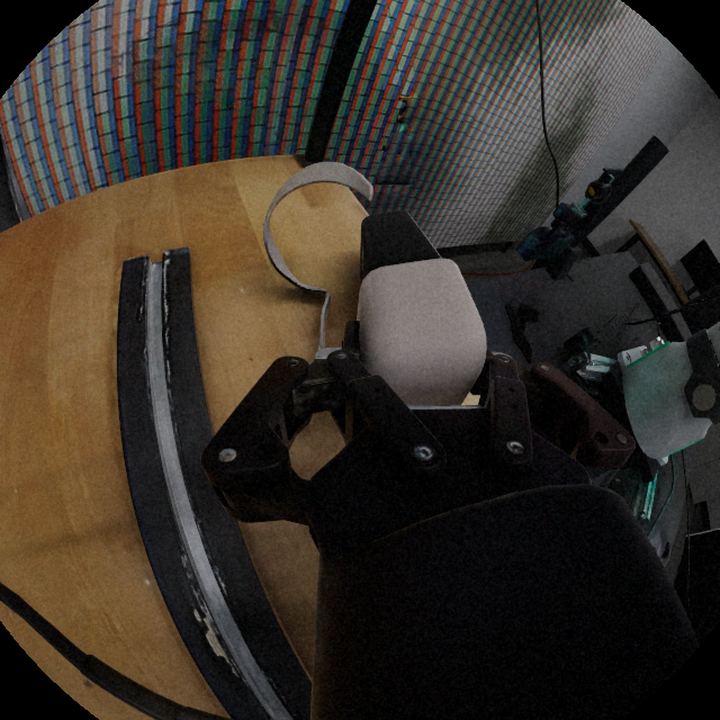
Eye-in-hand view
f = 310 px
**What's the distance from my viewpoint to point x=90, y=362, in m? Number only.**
0.183

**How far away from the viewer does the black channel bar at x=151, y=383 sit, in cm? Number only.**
18.7

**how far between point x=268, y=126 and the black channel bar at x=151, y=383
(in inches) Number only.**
24.7

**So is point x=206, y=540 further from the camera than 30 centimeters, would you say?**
no

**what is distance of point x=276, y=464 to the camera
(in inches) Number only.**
2.8

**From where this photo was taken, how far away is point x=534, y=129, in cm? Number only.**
83.0

